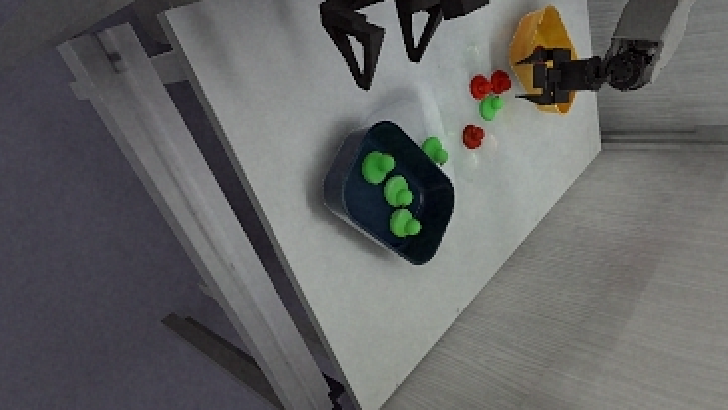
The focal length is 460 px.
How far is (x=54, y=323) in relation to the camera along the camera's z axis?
3.814 ft

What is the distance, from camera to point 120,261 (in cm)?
123.9

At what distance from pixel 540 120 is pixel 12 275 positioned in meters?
1.262

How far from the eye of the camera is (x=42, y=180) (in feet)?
3.688

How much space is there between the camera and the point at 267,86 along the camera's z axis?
63.0cm

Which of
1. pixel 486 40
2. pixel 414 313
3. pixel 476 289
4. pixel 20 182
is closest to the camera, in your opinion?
pixel 414 313

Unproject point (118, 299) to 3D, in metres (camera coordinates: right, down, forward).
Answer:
(-0.608, 0.244, 1.244)

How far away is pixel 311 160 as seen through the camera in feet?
2.248

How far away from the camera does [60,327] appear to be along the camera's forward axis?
1.171m

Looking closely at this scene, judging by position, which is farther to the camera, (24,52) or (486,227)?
(486,227)

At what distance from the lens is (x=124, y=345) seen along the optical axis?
1263 mm

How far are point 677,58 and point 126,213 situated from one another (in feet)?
4.948

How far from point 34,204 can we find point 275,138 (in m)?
0.772

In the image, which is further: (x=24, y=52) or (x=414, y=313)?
(x=414, y=313)

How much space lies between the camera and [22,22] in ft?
1.861

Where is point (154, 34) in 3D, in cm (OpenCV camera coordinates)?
(-47.4, -39.3, 115.6)

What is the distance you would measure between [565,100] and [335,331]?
617 mm
